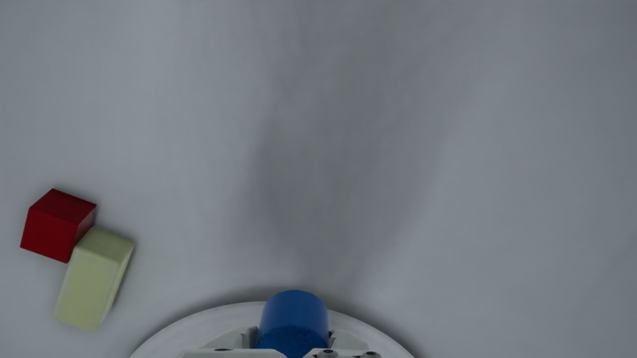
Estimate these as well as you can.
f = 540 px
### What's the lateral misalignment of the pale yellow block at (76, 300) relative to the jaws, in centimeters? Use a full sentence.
Relative to the jaws, the side-to-side position of the pale yellow block at (76, 300) is 9.6 cm to the left.

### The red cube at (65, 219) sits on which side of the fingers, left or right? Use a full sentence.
With respect to the fingers, the red cube at (65, 219) is located on the left.

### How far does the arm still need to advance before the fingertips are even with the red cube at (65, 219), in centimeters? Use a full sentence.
The approach-axis offset between the TCP and the red cube at (65, 219) is 2.1 cm.

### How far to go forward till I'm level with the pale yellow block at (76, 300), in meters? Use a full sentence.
The remaining forward travel before the fingers are even with the pale yellow block at (76, 300) is 0.032 m.

